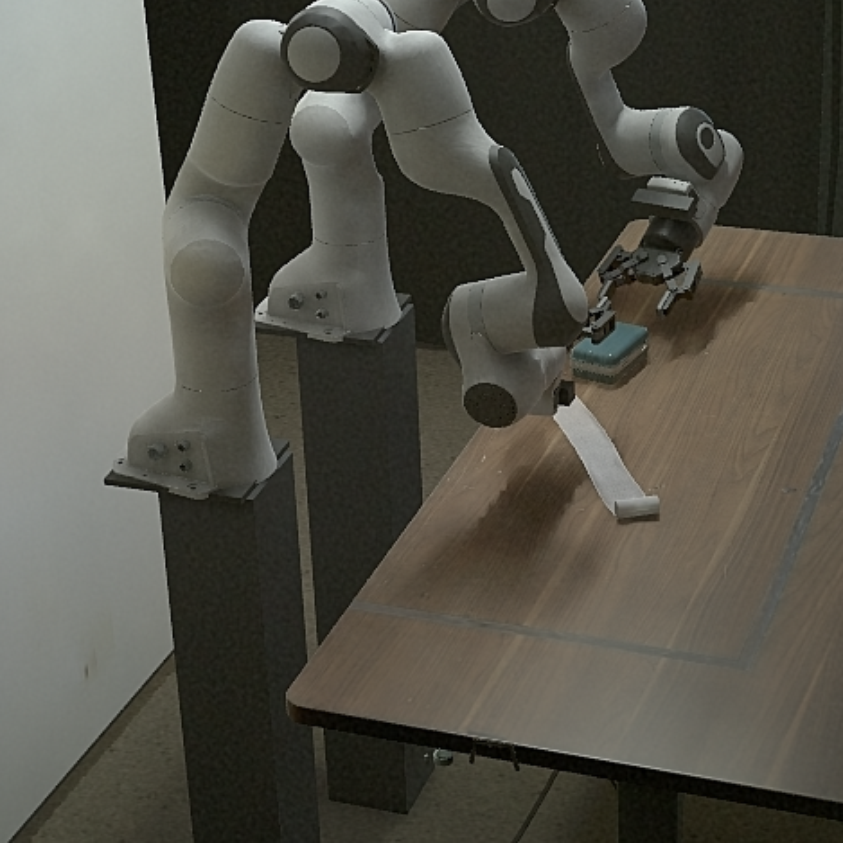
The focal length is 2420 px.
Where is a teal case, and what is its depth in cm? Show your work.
Pixel: (585, 354)
Endpoints: (571, 375), (648, 336)
Size in the image = sqrt((648 - 571)^2 + (375 - 336)^2) = 86 px
Physical size: about 13.0 cm
Distance from the camera = focal length * physical size / size in the image = 2420 * 13.0 / 86 = 365.8 cm
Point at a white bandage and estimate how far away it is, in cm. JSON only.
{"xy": [599, 459], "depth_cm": 323.4}
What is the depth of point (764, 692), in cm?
272.0
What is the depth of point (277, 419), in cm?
532.4
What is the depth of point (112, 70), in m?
3.921
